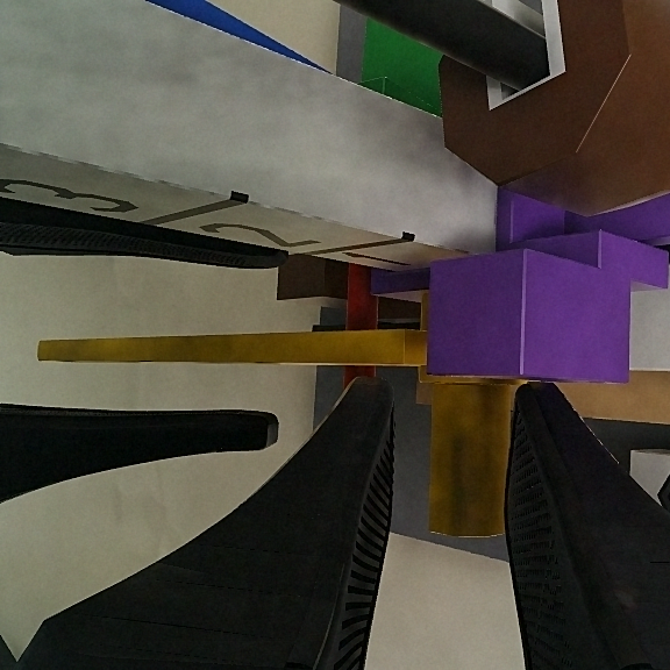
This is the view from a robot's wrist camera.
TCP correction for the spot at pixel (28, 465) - 7.8 cm left; 1.7 cm down.
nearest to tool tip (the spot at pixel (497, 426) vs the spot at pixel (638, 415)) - The spot at pixel (497, 426).
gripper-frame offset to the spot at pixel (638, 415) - 3.7 cm right; 1.5 cm down; 2.7 cm forward.
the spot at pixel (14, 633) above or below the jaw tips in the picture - Below.
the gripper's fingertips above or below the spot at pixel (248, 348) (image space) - Below.
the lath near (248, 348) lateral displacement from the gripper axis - 4.2 cm left.
